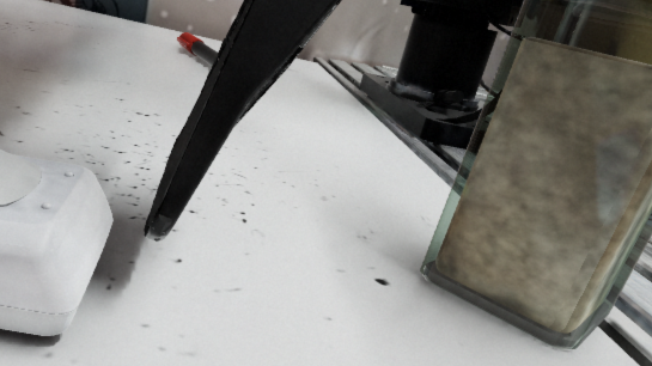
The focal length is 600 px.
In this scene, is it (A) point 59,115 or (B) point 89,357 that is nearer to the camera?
(B) point 89,357

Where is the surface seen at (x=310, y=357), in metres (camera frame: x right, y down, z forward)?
(-0.004, 0.039, 0.133)

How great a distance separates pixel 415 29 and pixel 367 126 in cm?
10.5

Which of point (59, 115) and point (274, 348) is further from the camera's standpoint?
point (59, 115)

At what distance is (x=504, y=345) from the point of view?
16.6 cm

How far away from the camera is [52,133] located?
0.754 ft

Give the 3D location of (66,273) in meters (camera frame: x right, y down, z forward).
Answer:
(-0.049, 0.017, 0.106)

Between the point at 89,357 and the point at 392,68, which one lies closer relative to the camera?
the point at 89,357

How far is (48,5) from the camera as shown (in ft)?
2.030

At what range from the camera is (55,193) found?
4.70 inches

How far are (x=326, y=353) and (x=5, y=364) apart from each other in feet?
0.225

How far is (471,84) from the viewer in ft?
1.571

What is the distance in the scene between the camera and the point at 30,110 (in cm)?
25.1

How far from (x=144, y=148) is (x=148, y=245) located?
0.298ft

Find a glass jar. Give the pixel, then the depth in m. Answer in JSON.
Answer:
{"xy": [509, 229], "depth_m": 0.176}

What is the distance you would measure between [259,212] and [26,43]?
0.276 m

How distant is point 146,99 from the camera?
0.326m

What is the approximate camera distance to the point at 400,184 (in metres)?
0.295
